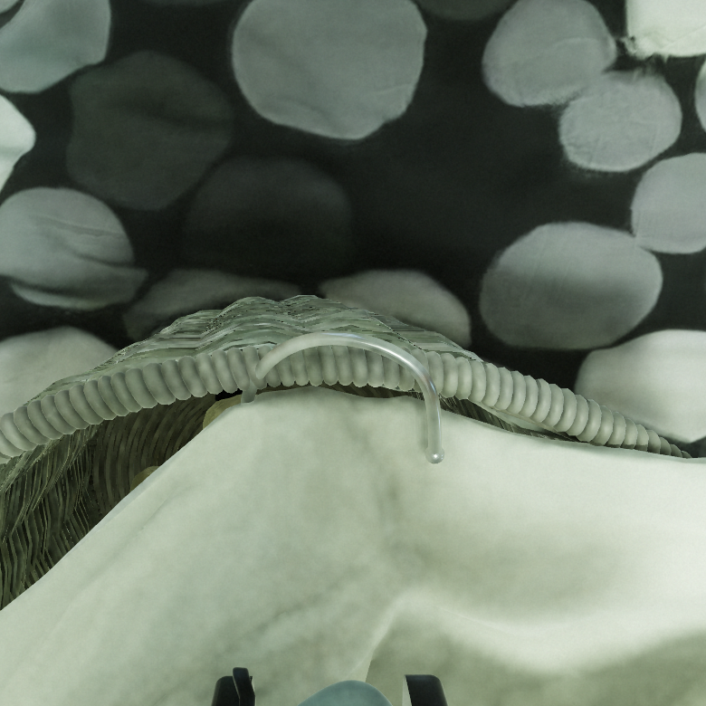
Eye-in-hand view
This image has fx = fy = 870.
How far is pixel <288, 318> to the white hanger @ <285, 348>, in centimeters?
8.7
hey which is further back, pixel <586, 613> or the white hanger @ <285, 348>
pixel <586, 613>
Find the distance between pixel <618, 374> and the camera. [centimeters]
46.0
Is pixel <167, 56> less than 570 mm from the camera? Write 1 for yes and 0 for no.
1
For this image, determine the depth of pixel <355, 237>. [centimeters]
42.0
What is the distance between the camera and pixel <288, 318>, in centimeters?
25.0
